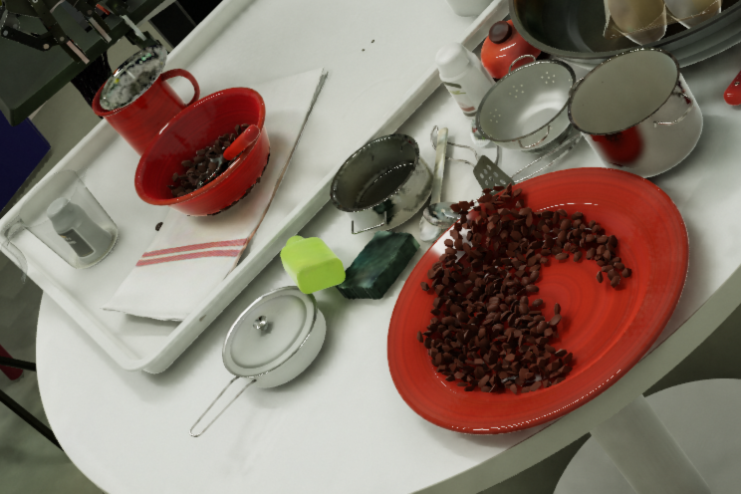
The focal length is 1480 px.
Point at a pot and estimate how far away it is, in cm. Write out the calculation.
Location: (386, 171)
Edge pixels: (341, 211), (423, 158)
Size in pixels = sqrt((423 - 341)**2 + (211 - 158)**2) = 98 px
Physical size ~ 8.9 cm
Depth = focal length * physical size / size in pixels = 1480 * 8.9 / 98 = 134.4 cm
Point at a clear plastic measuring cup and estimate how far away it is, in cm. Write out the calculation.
Location: (81, 229)
Edge pixels: (33, 190), (72, 266)
Size in pixels = sqrt((72 - 33)**2 + (266 - 190)**2) = 85 px
Physical size ~ 9.4 cm
Depth = focal length * physical size / size in pixels = 1480 * 9.4 / 85 = 163.7 cm
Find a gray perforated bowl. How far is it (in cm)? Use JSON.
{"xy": [529, 104], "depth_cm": 133.8}
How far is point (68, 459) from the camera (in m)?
2.674
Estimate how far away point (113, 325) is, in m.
1.498
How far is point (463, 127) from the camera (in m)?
1.395
